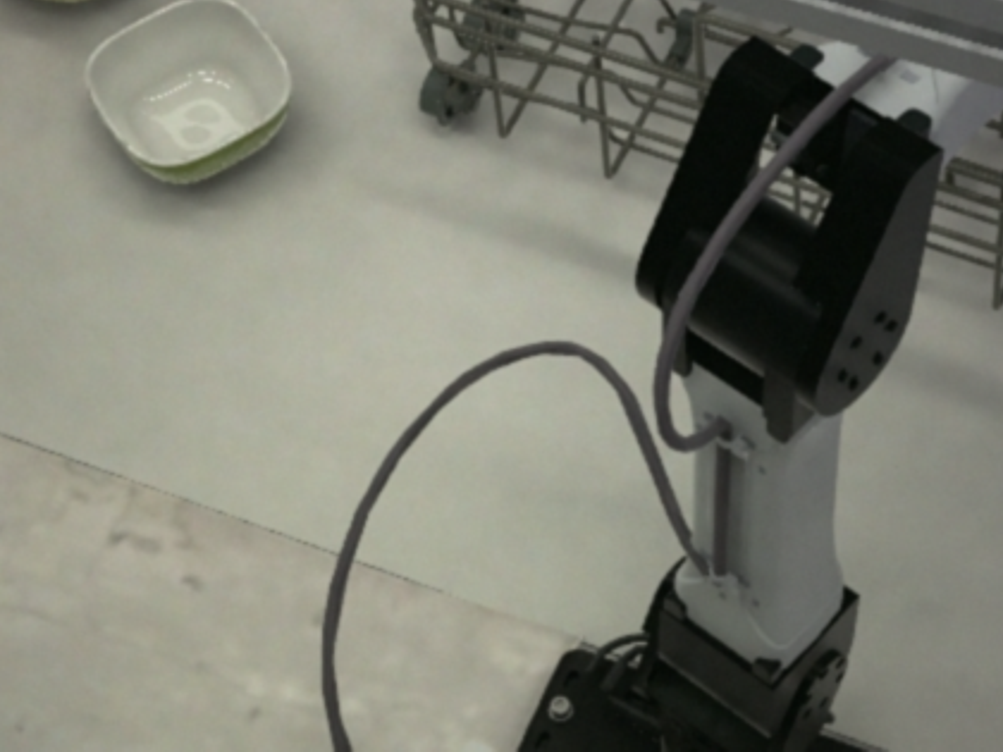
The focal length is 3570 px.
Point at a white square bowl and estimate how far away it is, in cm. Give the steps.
Pixel: (165, 75)
Edges: (116, 138), (269, 36)
Span in the image = sqrt((269 - 116)^2 + (138 - 36)^2) = 184 px
Actual span ≈ 10.3 cm
Distance from the camera = focal length * actual span / span in the image = 3570 * 10.3 / 184 = 199.8 cm
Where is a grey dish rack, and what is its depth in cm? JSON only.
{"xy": [483, 10], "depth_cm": 179.3}
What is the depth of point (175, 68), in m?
1.98
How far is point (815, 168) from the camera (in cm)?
140.7
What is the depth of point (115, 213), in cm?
194.1
